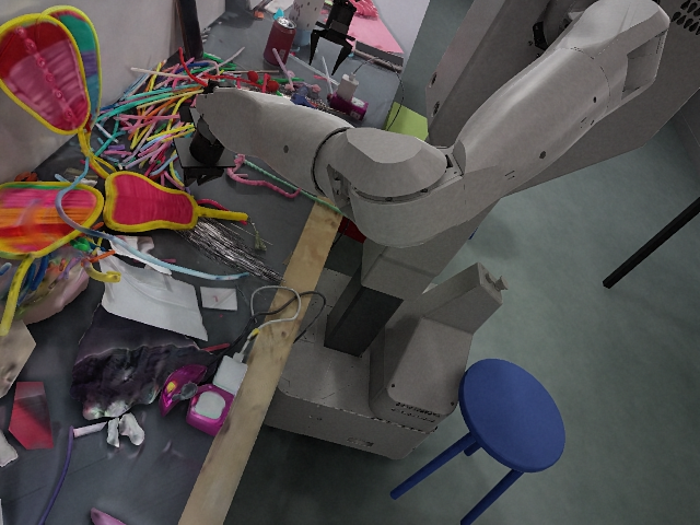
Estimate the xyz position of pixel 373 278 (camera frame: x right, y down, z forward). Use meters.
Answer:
(0.058, 0.039, 1.343)

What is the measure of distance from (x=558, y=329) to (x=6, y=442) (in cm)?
229.9

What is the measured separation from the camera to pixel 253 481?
150.5 cm

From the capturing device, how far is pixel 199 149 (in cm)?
95.4

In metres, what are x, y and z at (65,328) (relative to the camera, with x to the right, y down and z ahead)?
(-0.415, 0.096, 0.791)

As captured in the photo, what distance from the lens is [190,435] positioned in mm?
762

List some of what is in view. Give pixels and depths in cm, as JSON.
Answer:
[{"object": "pink fan", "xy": [121, 209], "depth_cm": 94.2}, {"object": "white paper sheet", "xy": [127, 296], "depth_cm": 76.9}, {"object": "red paper", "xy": [30, 403], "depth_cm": 70.2}]

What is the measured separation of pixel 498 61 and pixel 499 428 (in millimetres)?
899

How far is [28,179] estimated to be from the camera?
35.85 inches

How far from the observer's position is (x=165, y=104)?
1174 millimetres

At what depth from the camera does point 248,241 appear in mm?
1049

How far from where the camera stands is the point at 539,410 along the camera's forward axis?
1.478 m

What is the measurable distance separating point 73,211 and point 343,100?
2.763ft

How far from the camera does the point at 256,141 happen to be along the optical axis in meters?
0.758

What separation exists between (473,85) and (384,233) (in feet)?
1.646

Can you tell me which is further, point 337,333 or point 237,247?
point 337,333

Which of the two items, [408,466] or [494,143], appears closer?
[494,143]

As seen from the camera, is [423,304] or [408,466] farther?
[408,466]
